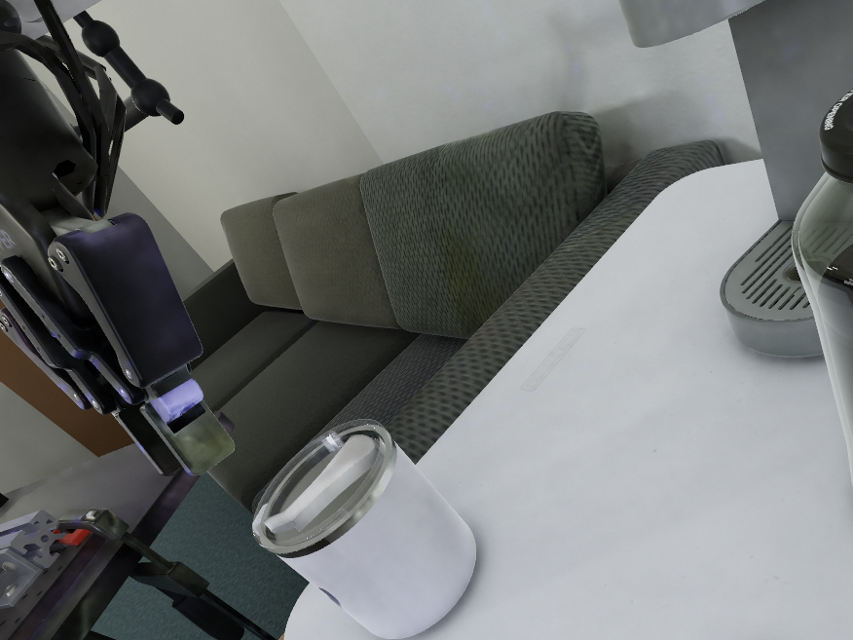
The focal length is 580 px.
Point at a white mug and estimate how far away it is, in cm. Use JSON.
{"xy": [404, 573], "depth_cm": 31.9}
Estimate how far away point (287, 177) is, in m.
1.896
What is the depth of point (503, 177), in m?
0.856
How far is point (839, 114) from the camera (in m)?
0.172
